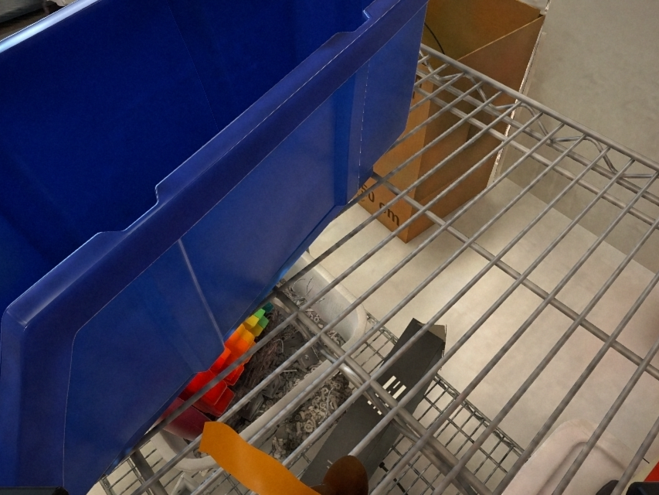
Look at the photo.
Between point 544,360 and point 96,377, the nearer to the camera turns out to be point 96,377.
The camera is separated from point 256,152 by eighteen centimetres.
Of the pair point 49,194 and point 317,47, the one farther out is point 317,47.
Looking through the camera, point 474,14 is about one hundred one centimetres away.
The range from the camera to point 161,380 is twenty-three centimetres.
